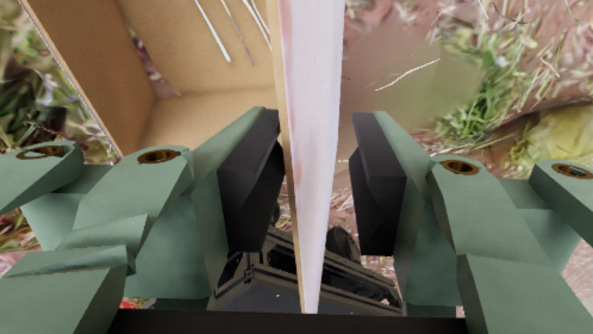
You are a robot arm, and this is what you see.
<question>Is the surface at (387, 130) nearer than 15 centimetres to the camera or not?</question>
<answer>Yes.</answer>
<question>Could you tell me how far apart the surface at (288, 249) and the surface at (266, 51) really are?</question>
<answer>40.2 centimetres.</answer>
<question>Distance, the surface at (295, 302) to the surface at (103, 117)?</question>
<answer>42.2 centimetres.</answer>
